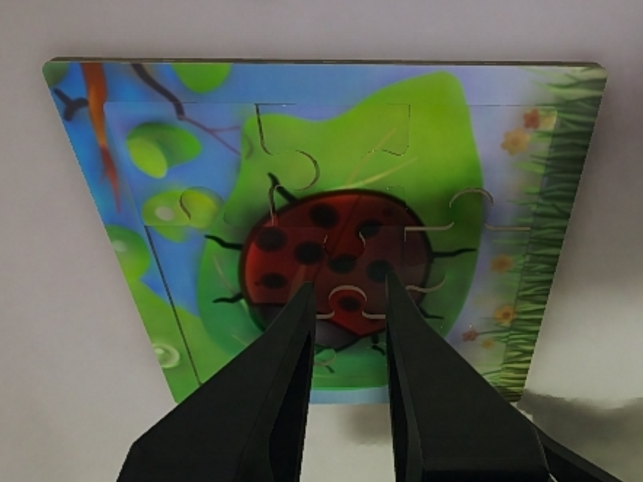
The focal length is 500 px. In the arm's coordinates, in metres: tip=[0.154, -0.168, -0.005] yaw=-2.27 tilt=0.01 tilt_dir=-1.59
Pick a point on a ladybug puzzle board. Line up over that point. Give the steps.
Ladybug puzzle board: at (218, 286)
Going straight down, the gripper lands at: (351, 258)
Offset right in the image ~ -0.047 m
Offset up in the image ~ -0.015 m
Image right, in the arm's axes = (cos(yaw), sin(yaw)) = (cos(-2.27), sin(-2.27)) = (-0.644, -0.765)
Image up, in the arm's axes = (-sin(yaw), cos(yaw)) = (0.765, -0.644)
Move = offset right * image right + offset up * image up = -0.047 * (-0.644, -0.765) + (-0.015) * (0.765, -0.644) = (0.019, 0.046) m
New position = tip + move = (0.154, -0.168) + (0.019, 0.046) = (0.173, -0.122) m
Distance to move = sqrt(0.019**2 + 0.046**2) = 0.050 m
Lined up already (within 0.02 m)? 0.050 >= 0.02, so no
